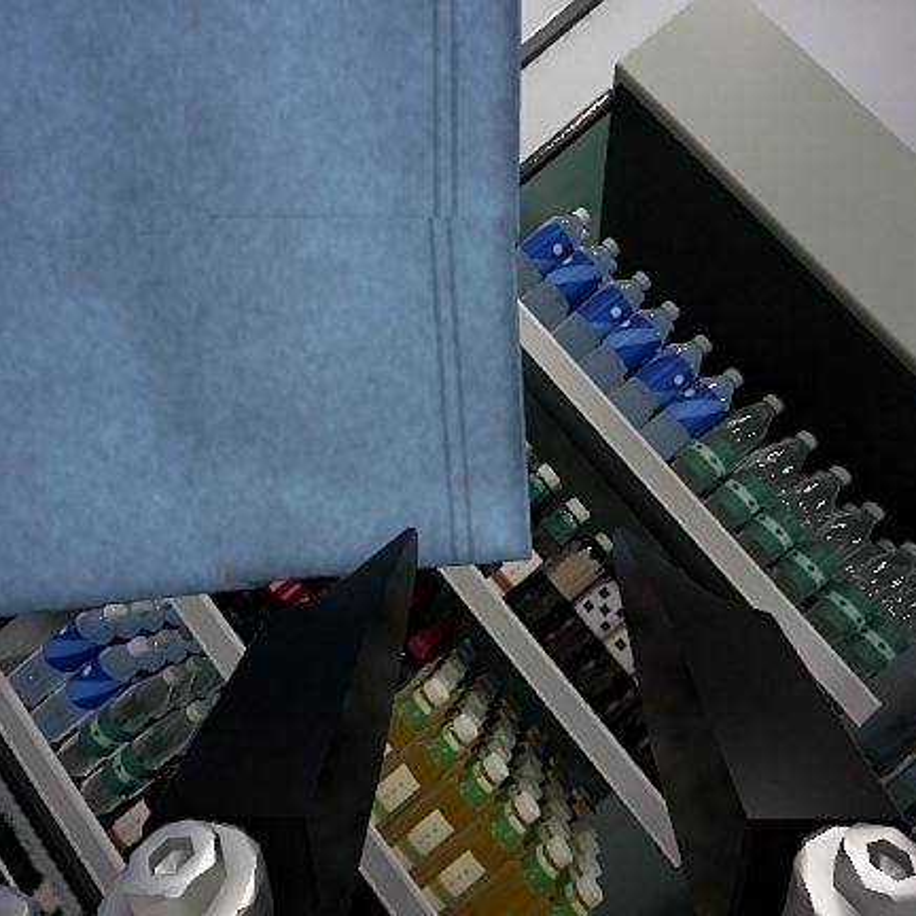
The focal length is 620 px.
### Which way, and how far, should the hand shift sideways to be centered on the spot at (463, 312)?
1.1 cm left to line up with the spot at (463, 312).

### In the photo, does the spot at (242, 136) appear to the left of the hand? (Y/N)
Y.

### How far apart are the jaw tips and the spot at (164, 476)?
8.7 cm, roughly.

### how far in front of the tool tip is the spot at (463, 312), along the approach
Around 5.2 cm to go.

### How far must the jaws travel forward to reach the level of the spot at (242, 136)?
5.7 cm or so.

